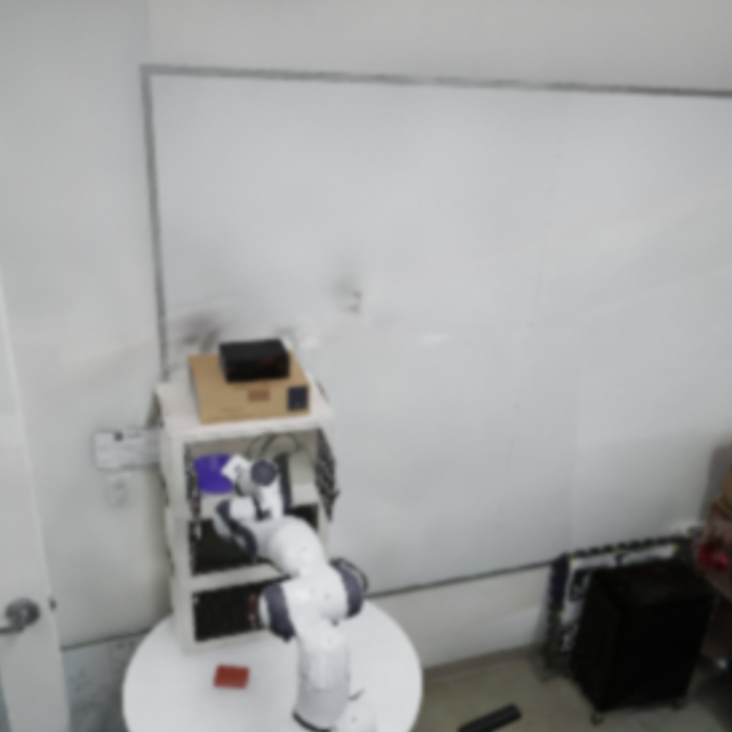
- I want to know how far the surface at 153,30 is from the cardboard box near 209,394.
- 3.0 feet
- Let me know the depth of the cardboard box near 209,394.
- 7.5 feet
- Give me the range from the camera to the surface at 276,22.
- 7.3 feet
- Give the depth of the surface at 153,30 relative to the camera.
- 7.1 feet
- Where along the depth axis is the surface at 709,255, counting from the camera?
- 9.8 feet
